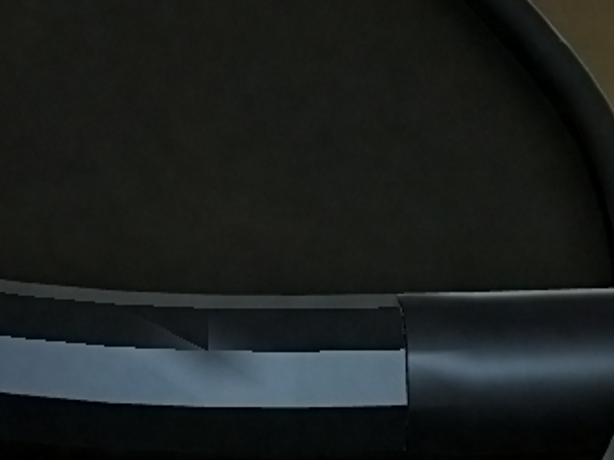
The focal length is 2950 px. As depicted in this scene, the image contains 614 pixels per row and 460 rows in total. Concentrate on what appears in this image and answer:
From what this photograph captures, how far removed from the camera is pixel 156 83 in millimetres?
301

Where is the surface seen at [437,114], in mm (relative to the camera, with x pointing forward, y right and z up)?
(303, 13, 12)

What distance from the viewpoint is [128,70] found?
0.30 metres

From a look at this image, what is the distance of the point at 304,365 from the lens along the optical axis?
0.25 meters

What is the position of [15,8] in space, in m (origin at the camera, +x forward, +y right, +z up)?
(0.307, -0.030, 0.023)

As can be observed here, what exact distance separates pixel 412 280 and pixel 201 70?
0.115 feet

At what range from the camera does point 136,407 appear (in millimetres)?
250

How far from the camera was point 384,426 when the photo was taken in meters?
0.25

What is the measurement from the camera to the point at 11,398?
250 millimetres

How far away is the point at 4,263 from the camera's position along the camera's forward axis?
281 millimetres

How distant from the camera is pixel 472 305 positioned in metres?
0.26

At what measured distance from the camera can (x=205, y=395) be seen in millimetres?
250

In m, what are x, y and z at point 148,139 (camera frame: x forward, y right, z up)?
(0.295, -0.016, 0.009)

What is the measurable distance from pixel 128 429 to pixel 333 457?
1.8 centimetres
